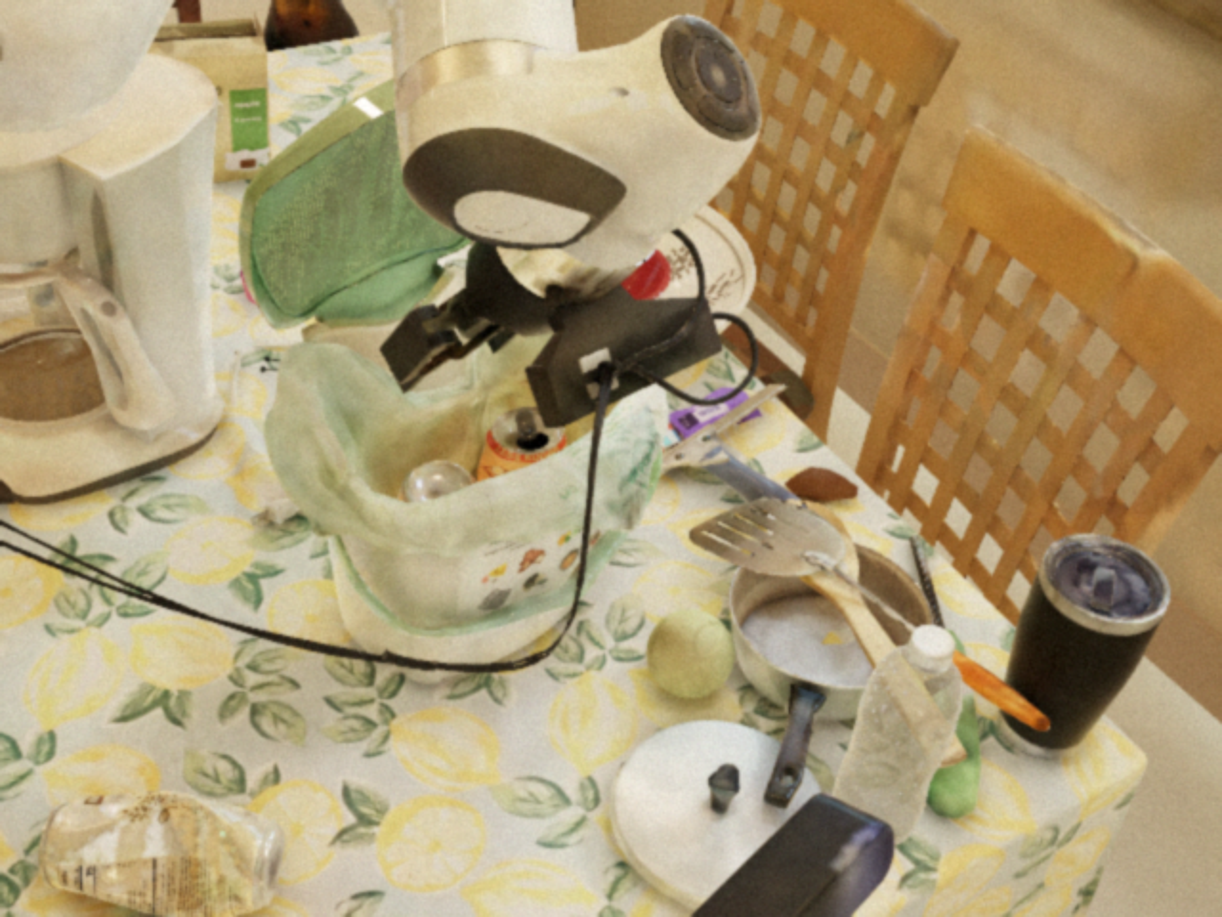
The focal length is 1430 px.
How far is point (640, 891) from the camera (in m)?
0.97
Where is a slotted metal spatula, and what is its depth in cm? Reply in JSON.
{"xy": [799, 535], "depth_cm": 115.7}
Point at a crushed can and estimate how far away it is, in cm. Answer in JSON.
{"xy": [199, 847], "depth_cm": 90.9}
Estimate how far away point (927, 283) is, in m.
1.48
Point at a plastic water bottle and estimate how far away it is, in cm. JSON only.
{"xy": [884, 726], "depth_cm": 92.8}
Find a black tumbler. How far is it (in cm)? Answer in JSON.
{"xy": [1072, 642], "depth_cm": 99.0}
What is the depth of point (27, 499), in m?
1.19
